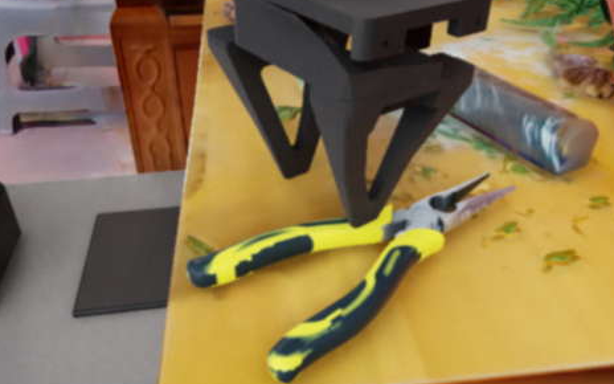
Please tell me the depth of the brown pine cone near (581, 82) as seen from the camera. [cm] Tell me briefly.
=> Looks like 40.8 centimetres.
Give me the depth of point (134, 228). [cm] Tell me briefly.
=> Estimated at 78.9 centimetres.
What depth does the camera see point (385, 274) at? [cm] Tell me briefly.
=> Roughly 23.1 centimetres from the viewpoint.
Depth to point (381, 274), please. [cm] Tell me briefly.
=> Close to 23.1 centimetres.
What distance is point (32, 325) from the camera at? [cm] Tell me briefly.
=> The camera is 65.2 centimetres from point (32, 325).
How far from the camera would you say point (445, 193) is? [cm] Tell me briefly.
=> Estimated at 28.4 centimetres.
